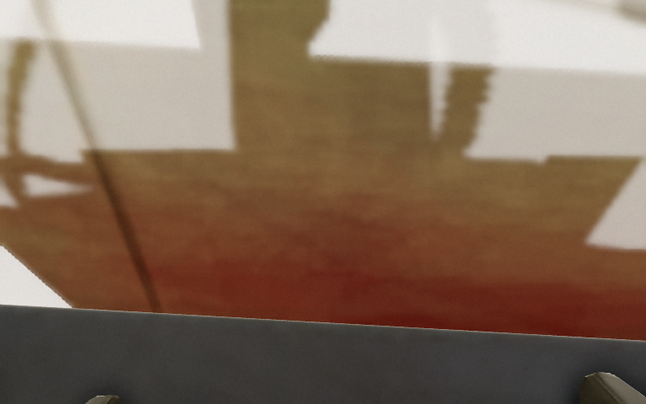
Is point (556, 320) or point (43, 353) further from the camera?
point (556, 320)

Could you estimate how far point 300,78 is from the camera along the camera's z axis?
0.106 metres

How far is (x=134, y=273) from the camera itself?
0.204m

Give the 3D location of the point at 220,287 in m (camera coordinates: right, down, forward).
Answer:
(-0.044, 0.036, 0.203)

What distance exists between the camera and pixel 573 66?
9.4 cm

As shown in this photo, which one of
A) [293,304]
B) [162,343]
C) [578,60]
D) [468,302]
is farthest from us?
[293,304]

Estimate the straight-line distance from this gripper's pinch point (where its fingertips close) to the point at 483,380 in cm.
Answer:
3.1

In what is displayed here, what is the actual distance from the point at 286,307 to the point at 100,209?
0.289ft

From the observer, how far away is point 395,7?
8.9 cm

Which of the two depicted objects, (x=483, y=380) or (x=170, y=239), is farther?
(x=170, y=239)

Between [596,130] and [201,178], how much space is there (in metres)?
0.104

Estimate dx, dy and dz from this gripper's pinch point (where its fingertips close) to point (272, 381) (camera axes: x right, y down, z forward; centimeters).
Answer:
(-1.6, -0.1, 1.0)

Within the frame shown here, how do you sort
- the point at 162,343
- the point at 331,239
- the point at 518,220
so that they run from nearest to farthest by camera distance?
the point at 162,343 < the point at 518,220 < the point at 331,239

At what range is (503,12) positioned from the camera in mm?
87

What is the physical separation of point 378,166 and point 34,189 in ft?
0.383

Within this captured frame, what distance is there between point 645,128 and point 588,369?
5.4 cm

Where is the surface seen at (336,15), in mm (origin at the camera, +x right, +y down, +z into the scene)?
(3, -36, 92)

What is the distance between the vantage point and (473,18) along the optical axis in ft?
0.291

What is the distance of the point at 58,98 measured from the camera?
4.82 inches

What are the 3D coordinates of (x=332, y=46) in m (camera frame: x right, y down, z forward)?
(0.002, -0.032, 0.098)

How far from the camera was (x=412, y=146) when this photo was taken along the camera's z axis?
11.8cm

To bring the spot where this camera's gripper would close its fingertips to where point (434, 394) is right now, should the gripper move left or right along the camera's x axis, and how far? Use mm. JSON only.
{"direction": "right", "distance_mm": 19}

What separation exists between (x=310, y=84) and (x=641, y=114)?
2.78 inches

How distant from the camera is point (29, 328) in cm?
11.8

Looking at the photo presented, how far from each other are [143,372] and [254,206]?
58mm

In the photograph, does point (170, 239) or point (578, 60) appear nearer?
point (578, 60)
